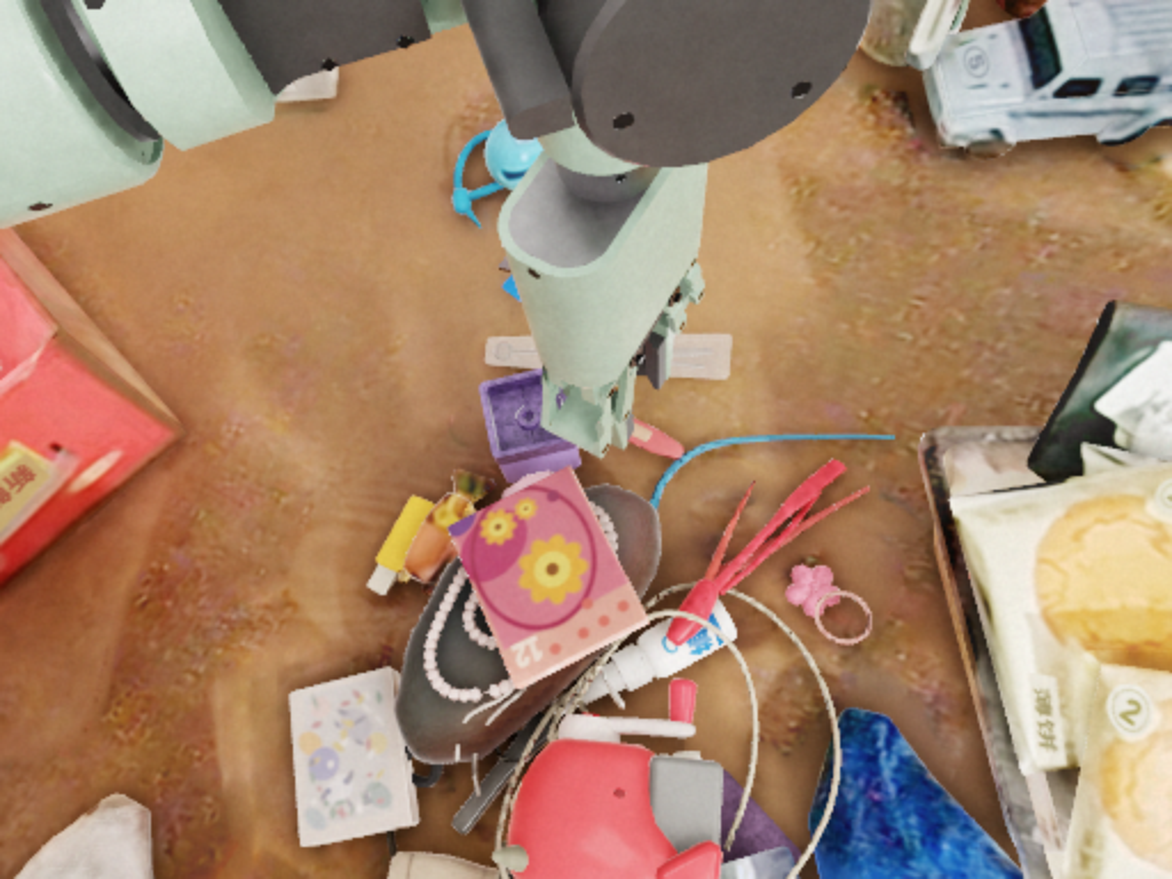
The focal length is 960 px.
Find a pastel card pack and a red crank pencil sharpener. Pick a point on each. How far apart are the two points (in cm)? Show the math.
Pastel card pack: pixel (346, 726), depth ≈ 48.6 cm
Red crank pencil sharpener: pixel (580, 786), depth ≈ 41.1 cm
Gap across the image ≈ 11.9 cm
Depth gap = 48.6 - 41.1 = 7.5 cm
Total distance = √(gap across the image² + depth gap²) = √(11.9² + 7.5²) = 14.1 cm
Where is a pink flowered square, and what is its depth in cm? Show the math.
Location: (557, 566)
Opposite edges: (503, 497), (583, 656)
Apparent size = √((583 - 503)² + (656 - 497)²) = 178 px
Physical size ≈ 8.8 cm
Depth = focal length × physical size / apparent size = 960 × 8.8 / 178 = 47.5 cm
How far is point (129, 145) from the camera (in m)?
0.20
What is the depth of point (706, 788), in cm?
41.6
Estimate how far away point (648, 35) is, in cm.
15.7
